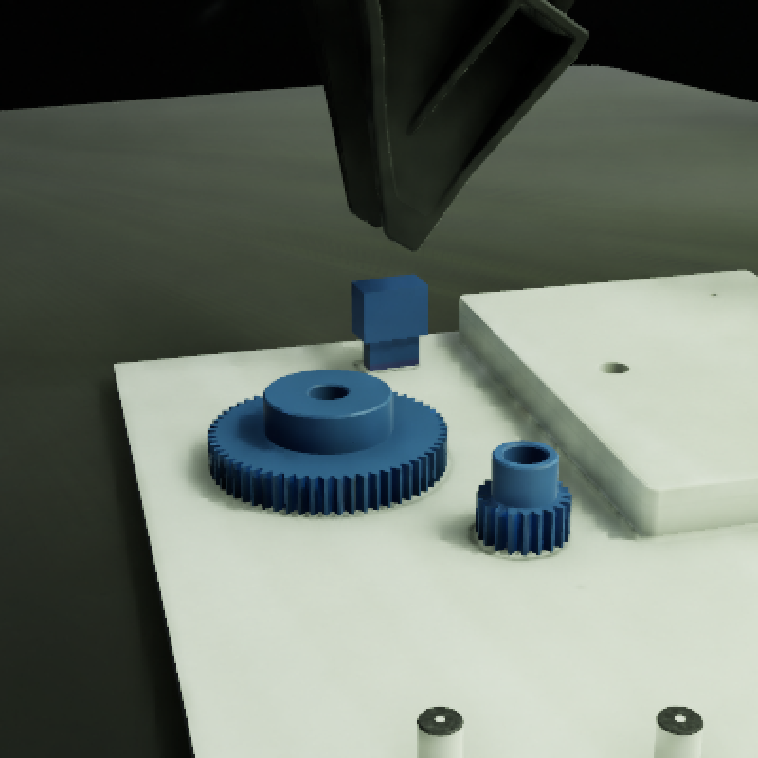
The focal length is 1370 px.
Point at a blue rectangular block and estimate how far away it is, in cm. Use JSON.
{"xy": [391, 323], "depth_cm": 41.8}
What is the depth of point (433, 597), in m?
0.30
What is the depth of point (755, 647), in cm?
28.1
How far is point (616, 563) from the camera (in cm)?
31.3
